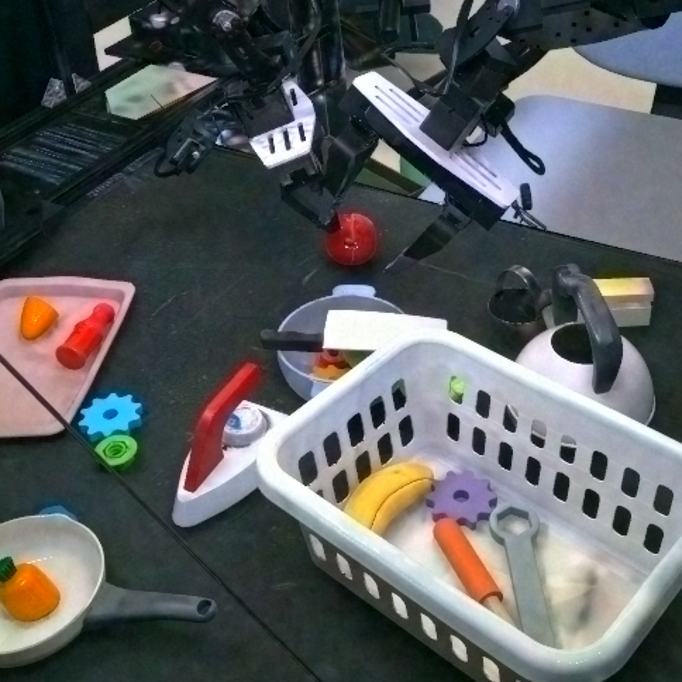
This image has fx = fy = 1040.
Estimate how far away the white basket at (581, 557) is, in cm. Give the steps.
True size ≈ 19.7 cm
Edge pixels: (395, 622), (565, 387)
Size in pixels = √((565 − 395)² + (622 − 387)²) = 290 px
Distance = focal length × true size / size in pixels = 1040 × 19.7 / 290 = 70.6 cm
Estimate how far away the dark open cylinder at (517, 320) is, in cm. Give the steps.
True size ≈ 8.0 cm
Edge pixels: (517, 265), (517, 352)
Size in pixels = 352 − 265 = 87 px
Distance = focal length × true size / size in pixels = 1040 × 8.0 / 87 = 95.6 cm
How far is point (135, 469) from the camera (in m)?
0.845
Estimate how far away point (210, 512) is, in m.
0.794
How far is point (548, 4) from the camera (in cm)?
65.4
